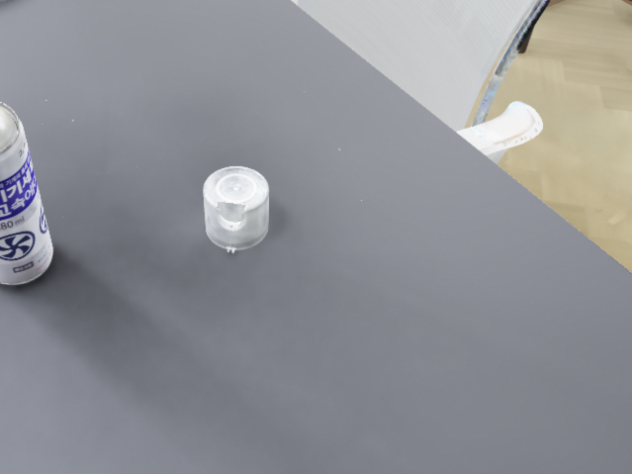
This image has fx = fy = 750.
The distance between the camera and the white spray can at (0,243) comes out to 23 inches.
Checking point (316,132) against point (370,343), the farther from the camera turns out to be point (316,132).
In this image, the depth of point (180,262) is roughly 27 inches.
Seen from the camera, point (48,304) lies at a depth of 25 inches.
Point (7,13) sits 36 inches from the camera.
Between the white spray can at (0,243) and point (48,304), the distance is 3 inches.
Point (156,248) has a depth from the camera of 27 inches.
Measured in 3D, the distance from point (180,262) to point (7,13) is 18 inches.
